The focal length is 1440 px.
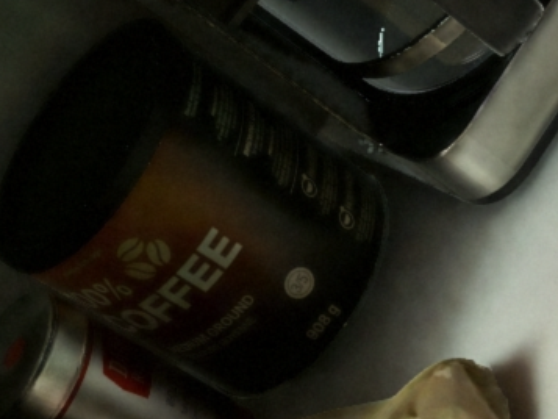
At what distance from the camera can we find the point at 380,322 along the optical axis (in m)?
0.769

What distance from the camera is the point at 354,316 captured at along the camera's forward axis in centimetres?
78.6

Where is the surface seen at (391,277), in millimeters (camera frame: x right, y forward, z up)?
(60, 783, -37)

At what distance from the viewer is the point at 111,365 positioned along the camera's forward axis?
742mm

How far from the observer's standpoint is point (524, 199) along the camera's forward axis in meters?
0.732

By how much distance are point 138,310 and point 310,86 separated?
14.9cm

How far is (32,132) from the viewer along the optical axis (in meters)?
0.835

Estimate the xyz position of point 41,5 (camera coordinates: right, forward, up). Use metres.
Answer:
(-0.147, 0.884, 0.127)

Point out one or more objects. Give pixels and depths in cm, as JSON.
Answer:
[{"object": "large coffee can", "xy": [279, 279], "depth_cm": 76.3}]

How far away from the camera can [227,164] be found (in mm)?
741

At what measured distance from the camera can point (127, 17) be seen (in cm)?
91.1

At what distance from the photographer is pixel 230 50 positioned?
76.5 cm

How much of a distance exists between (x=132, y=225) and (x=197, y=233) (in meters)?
0.035
